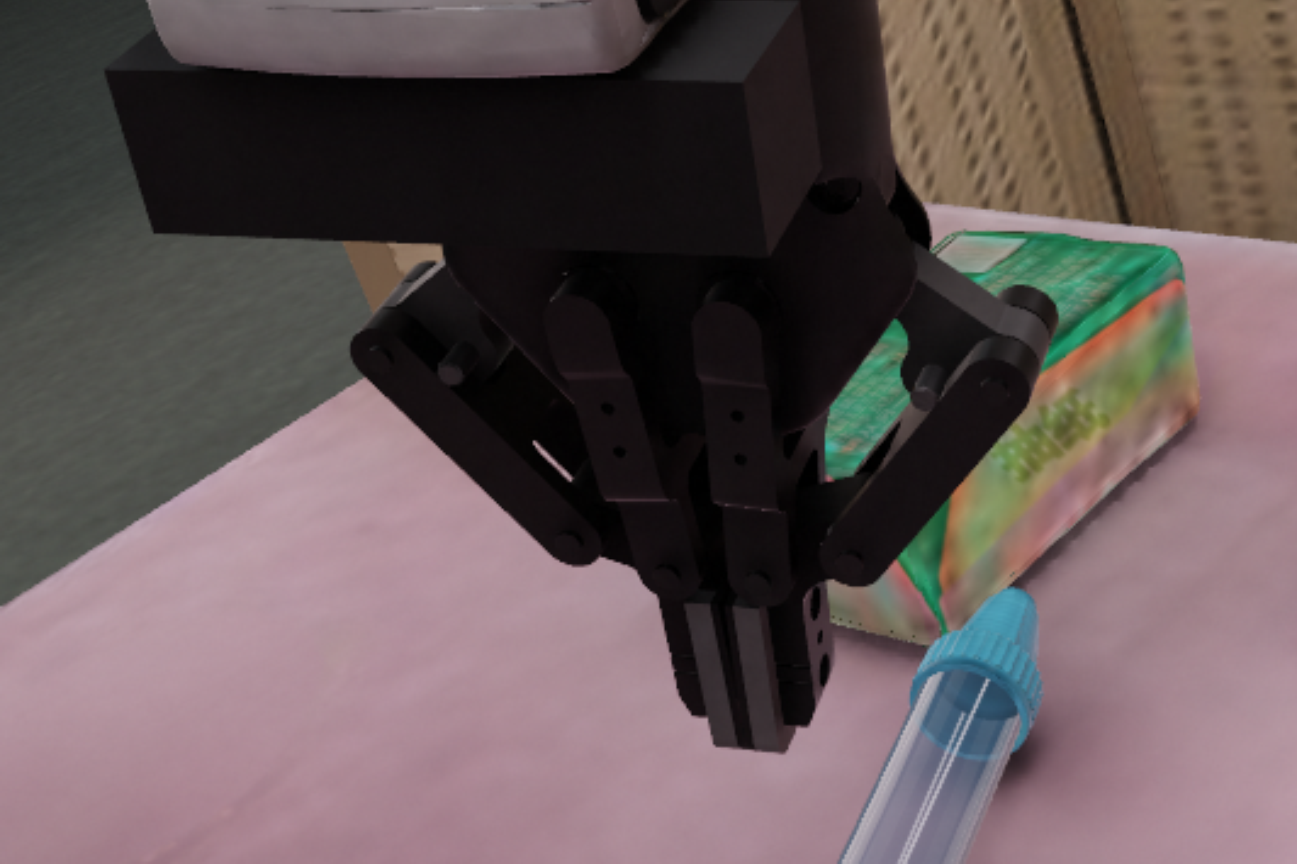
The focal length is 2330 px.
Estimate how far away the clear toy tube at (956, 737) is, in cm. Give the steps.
True size ≈ 2.7 cm
Endpoints: (905, 716), (1007, 759)
Size in pixels = √((1007 − 905)² + (759 − 716)²) = 111 px
Depth = focal length × true size ÷ size in pixels = 2330 × 2.7 ÷ 111 = 56.7 cm
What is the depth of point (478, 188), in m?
0.306
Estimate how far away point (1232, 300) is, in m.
0.769
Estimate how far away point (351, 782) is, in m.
0.658
